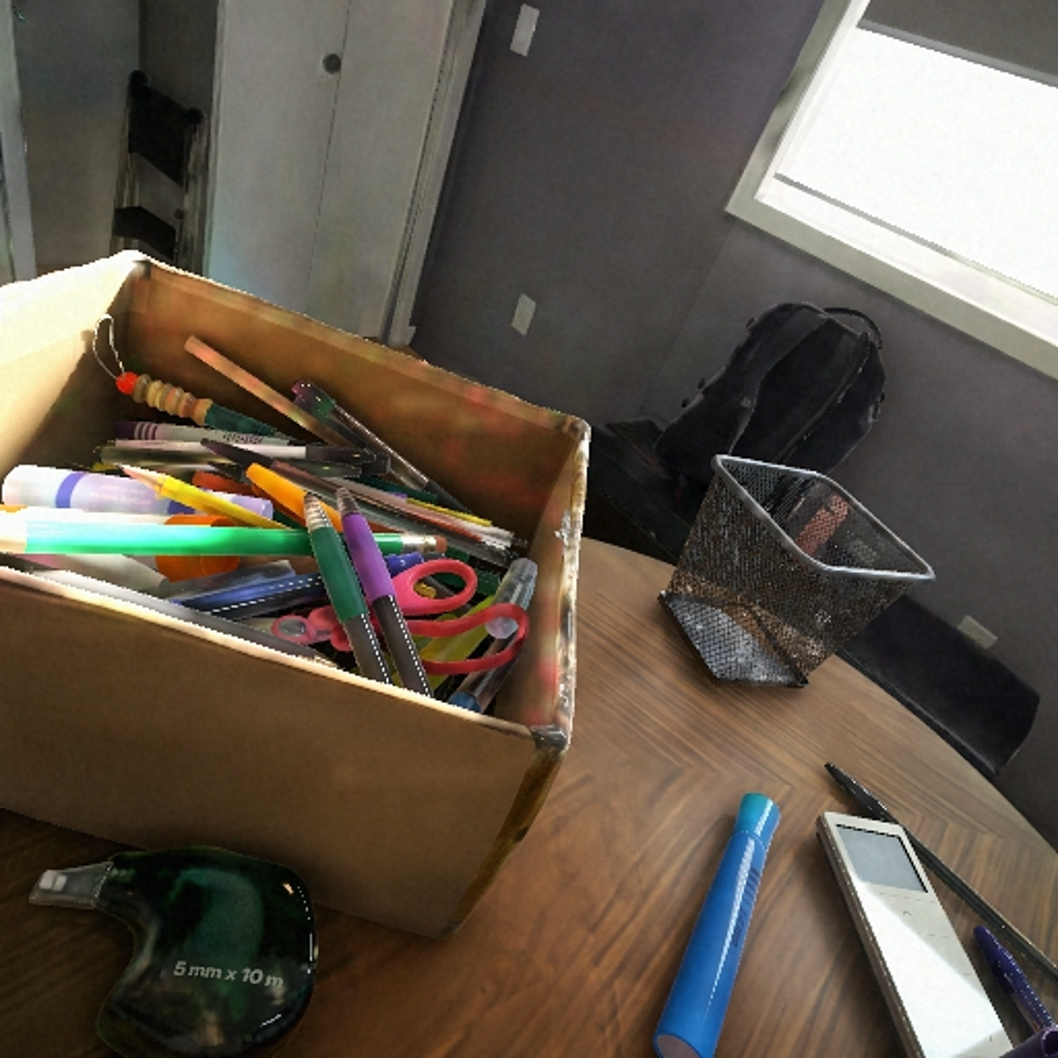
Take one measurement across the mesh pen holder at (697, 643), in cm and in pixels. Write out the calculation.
True size ≈ 13.0 cm
Edge pixels: (682, 636), (851, 495)
Apparent size = √((851 − 682)² + (636 − 495)²) = 220 px
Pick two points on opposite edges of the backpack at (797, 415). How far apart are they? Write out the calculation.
True size ≈ 37.6 cm
Edge pixels: (729, 359), (846, 455)
Apparent size = √((846 − 729)² + (455 − 359)²) = 151 px
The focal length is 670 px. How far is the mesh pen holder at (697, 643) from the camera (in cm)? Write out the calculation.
Depth = focal length × true size ÷ apparent size = 670 × 13.0 ÷ 220 = 39.6 cm
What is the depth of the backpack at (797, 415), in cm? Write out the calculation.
Depth = focal length × true size ÷ apparent size = 670 × 37.6 ÷ 151 = 166.8 cm
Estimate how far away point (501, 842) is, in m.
0.190
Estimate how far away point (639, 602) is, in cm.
41.7
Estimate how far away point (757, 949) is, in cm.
26.2
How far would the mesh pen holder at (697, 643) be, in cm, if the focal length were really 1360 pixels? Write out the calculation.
Depth = focal length × true size ÷ apparent size = 1360 × 13.0 ÷ 220 = 80.4 cm
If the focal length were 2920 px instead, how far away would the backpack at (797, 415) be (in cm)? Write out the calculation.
Depth = focal length × true size ÷ apparent size = 2920 × 37.6 ÷ 151 = 727.1 cm
